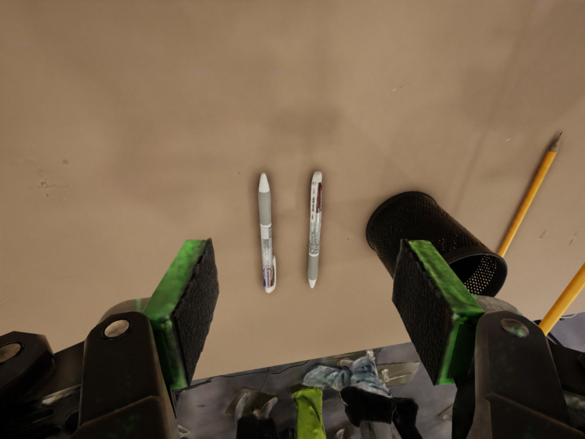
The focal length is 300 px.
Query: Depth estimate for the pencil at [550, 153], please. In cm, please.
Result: approx. 30.4 centimeters
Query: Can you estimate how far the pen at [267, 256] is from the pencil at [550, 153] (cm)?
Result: approx. 30.5 centimeters
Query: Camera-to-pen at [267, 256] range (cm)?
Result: approx. 30.0 centimeters
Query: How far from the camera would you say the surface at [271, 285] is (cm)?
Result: approx. 32.5 centimeters
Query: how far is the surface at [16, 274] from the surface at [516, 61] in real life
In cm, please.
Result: approx. 47.3 centimeters
